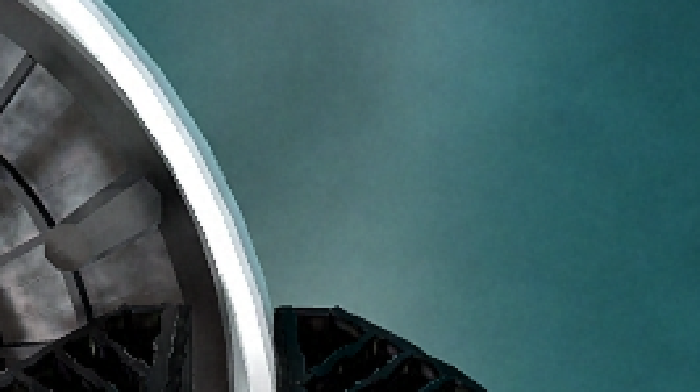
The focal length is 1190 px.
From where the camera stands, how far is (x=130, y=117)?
0.12 meters

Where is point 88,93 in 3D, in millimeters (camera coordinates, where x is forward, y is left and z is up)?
(123, 27, 11)

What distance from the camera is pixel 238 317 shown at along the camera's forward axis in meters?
0.10

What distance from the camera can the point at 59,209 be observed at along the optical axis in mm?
131

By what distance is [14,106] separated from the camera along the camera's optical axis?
5.10 inches

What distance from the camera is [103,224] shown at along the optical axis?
0.337ft

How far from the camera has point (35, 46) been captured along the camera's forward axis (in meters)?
0.12

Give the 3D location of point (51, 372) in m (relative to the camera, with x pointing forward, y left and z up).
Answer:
(0.096, 0.025, -0.014)

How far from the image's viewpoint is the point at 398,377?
0.320 feet

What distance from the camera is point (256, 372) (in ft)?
0.33

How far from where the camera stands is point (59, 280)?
13.2 cm

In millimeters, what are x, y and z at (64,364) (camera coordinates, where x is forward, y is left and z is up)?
(95, 23, -14)
